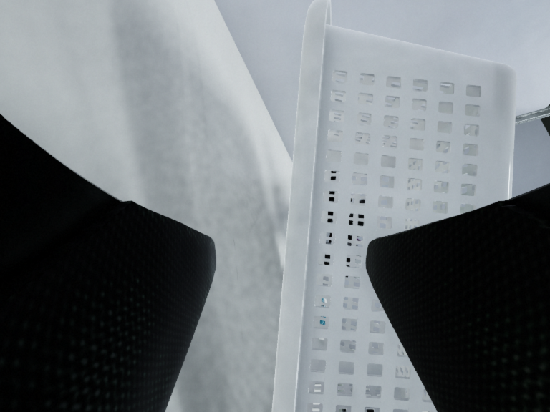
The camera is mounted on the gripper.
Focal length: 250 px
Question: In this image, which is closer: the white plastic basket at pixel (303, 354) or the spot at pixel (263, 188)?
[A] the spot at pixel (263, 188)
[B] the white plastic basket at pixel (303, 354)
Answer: B

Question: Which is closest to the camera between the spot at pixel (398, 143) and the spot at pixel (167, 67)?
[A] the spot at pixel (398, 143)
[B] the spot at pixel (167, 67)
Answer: A

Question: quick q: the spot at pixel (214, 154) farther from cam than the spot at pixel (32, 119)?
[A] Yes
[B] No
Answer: A

